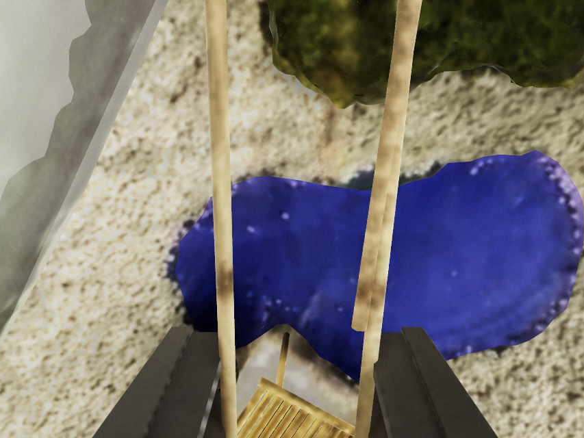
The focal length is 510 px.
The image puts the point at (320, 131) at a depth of 7.4 inches.
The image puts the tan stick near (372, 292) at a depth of 3.5 inches.
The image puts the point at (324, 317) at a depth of 8.7 inches.
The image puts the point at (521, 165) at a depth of 7.6 inches.
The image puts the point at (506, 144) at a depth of 7.5 inches.
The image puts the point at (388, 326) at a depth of 8.7 inches.
